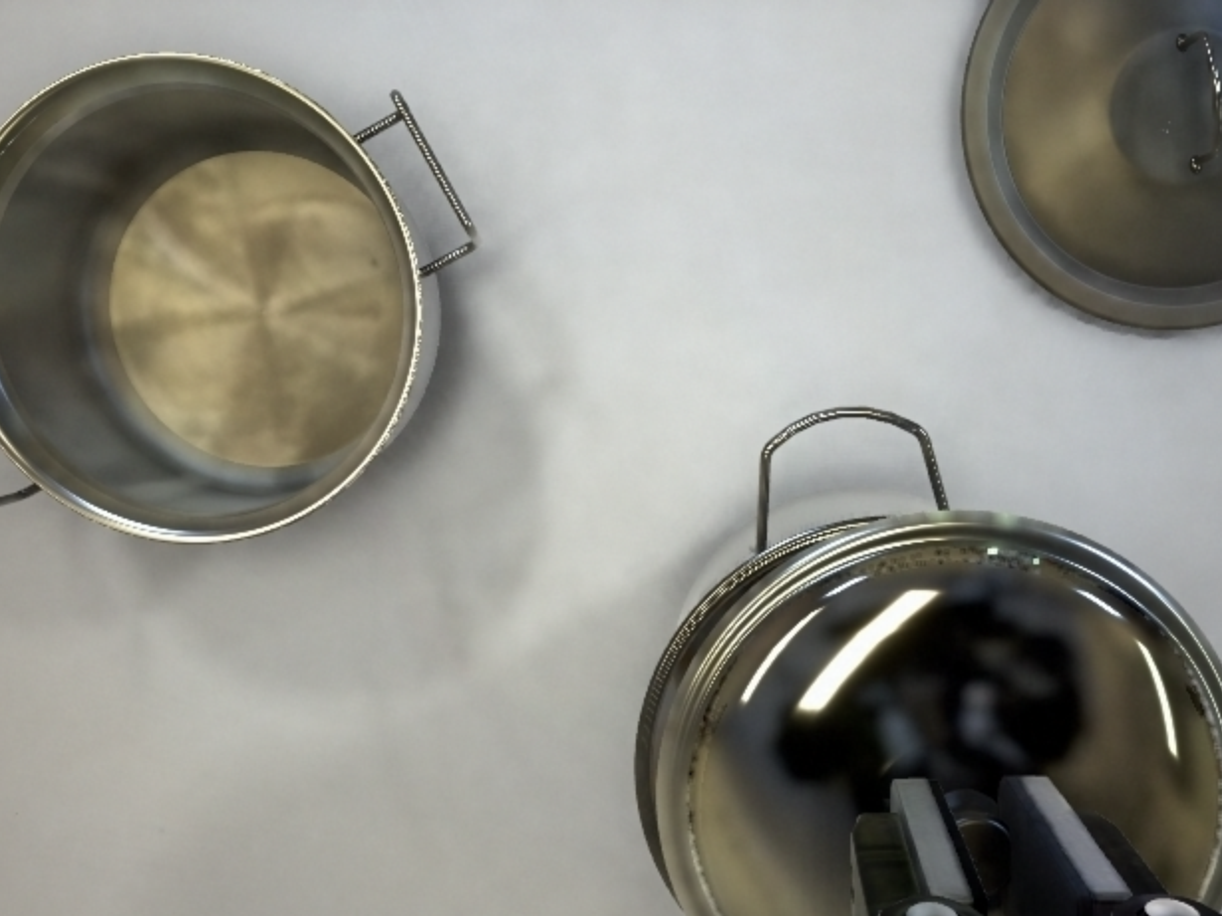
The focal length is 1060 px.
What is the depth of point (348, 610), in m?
0.27
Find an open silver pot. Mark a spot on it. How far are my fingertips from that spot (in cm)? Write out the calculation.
Where the fingertips would meet: pixel (965, 840), depth: about 15.7 cm
Open silver pot: pixel (227, 316), depth: about 25.6 cm
Forward = object depth - fingertip depth = 25.6 - 15.7 = 9.9 cm
Right of the fingertips: about -15.5 cm
Down from the fingertips: about -9.3 cm
Total distance = sqrt(forward^2 + right^2 + down^2) = sqrt(9.9^2 + (-15.5)^2 + (-9.3)^2) = 20.6 cm
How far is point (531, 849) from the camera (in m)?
0.27
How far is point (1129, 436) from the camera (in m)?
0.25
